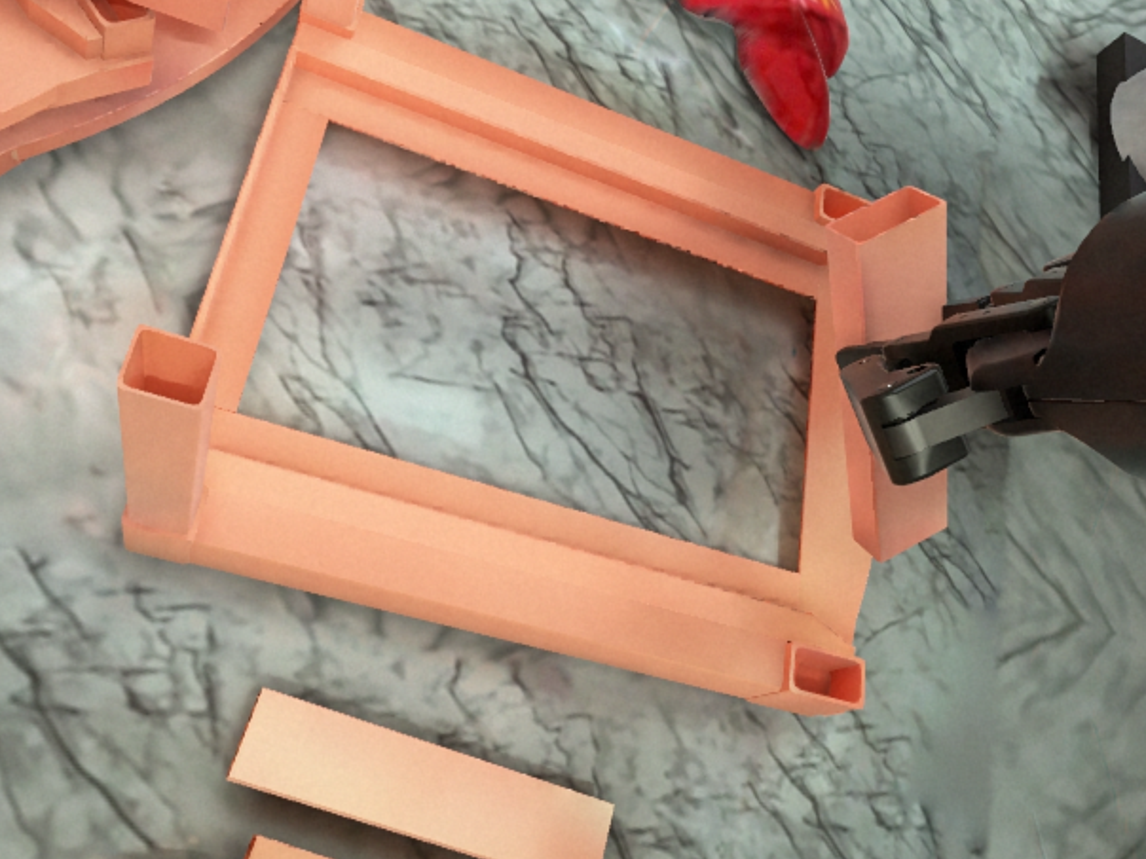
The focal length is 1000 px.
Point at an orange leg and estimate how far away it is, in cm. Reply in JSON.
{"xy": [869, 283], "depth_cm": 34.1}
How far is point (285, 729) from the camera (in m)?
0.394
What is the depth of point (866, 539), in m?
0.430
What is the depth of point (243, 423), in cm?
42.6
